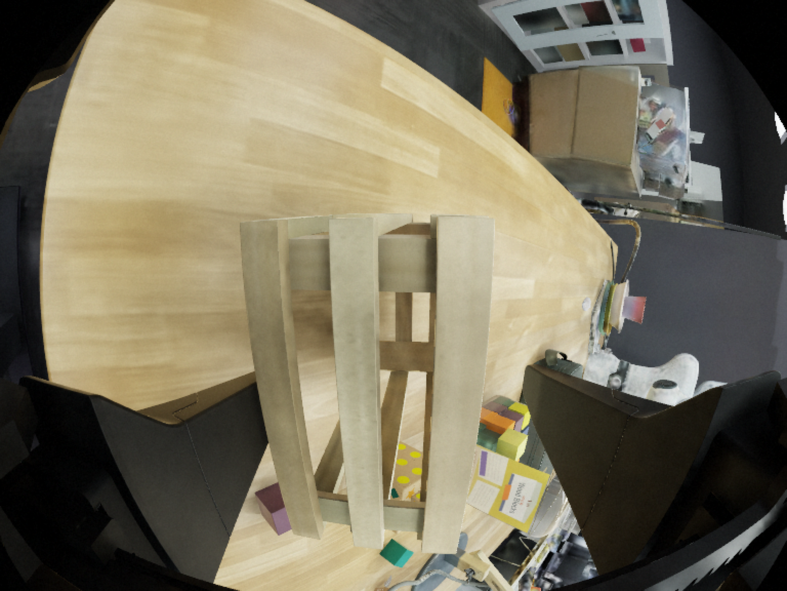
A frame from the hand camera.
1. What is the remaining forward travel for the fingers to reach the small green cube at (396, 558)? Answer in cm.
Estimated 13 cm.
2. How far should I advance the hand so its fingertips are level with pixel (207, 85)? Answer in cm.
6 cm along the approach axis.
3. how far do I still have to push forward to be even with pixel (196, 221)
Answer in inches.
2 in along the approach axis.
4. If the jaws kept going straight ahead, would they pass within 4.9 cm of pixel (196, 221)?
no
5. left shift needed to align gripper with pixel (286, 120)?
yes
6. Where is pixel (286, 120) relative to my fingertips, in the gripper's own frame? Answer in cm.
Go 7 cm to the left, 11 cm up and 9 cm forward.
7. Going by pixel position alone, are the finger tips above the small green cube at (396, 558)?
Yes.
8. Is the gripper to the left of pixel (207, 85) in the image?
no
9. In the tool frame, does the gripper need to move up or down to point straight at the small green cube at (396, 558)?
Go down.
